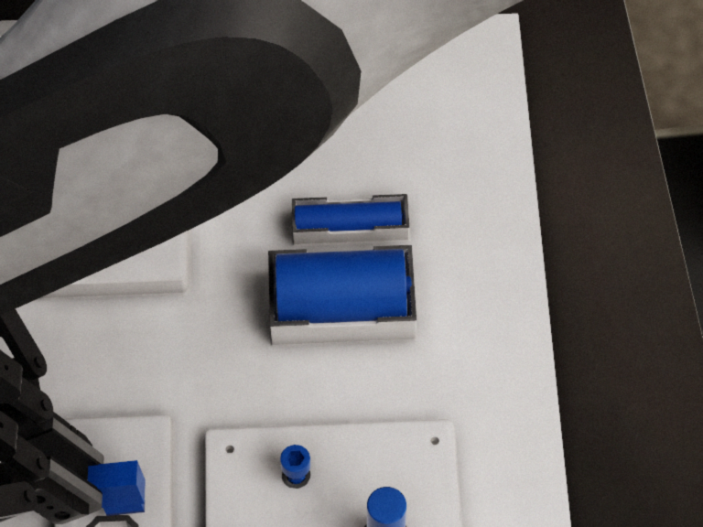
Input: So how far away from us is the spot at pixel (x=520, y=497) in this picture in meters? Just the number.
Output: 0.833
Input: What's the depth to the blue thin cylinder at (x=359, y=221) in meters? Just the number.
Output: 0.885
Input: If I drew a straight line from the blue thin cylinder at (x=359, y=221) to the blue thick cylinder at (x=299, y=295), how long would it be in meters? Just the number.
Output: 0.057
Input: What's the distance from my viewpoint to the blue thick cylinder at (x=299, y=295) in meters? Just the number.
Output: 0.847
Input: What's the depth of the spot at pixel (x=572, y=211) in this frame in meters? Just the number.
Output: 0.910
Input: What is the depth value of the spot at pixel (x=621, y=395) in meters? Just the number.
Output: 0.863
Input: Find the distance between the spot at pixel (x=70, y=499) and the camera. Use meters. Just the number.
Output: 0.776
